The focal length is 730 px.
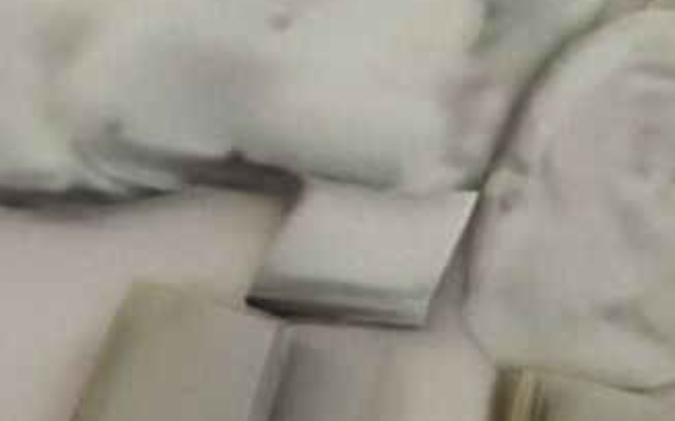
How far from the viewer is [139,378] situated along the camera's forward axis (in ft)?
1.24

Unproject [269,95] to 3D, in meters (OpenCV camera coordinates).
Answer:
(-0.037, -0.065, 0.432)

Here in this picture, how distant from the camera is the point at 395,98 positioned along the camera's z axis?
1.397 ft

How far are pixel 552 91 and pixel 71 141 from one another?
0.29 meters

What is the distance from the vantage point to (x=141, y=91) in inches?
17.35

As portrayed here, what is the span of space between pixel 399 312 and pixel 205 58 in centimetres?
18.4

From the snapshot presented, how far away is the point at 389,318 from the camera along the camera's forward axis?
0.42 meters

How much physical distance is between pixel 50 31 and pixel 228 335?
21.2cm

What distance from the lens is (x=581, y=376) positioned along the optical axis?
1.320 ft

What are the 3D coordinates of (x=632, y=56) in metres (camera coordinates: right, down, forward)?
(0.191, -0.100, 0.454)

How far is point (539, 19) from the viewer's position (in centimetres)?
45.9

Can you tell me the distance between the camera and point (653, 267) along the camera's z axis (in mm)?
414

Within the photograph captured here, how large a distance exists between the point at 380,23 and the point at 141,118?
147 millimetres

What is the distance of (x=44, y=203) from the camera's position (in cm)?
45.3

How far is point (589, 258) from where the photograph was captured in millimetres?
422

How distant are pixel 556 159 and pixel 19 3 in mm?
328

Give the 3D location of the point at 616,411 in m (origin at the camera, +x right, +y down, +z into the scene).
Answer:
(0.146, 0.106, 0.364)
